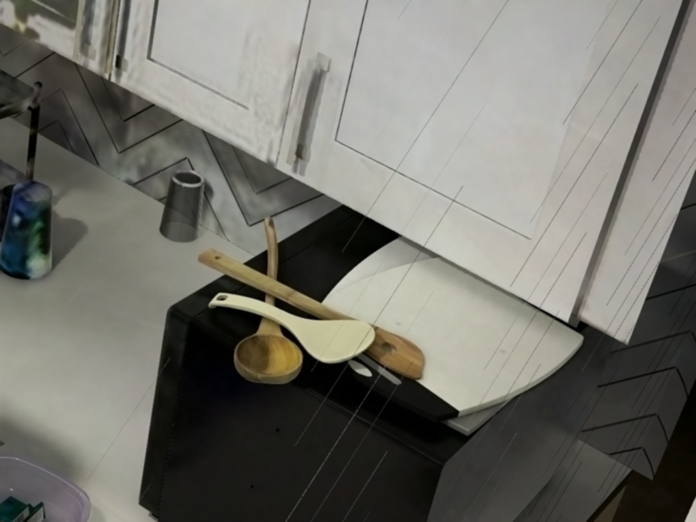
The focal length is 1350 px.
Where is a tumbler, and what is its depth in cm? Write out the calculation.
Pixel: (181, 214)
Endpoints: (178, 241), (187, 169)
Size in the image = √((187 − 178)² + (241 − 169)²) = 73 px
Actual size ≈ 12.3 cm
Distance from the camera = focal length × actual size ÷ size in the image = 1350 × 12.3 ÷ 73 = 227.5 cm
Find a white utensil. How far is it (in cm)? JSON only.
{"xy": [318, 338], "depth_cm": 148.8}
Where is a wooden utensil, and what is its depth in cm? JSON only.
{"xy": [286, 357], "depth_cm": 146.2}
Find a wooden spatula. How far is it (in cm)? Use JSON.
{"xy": [240, 272], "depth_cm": 156.1}
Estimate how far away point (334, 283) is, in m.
1.635
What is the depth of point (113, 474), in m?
1.756
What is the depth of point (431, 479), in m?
1.402
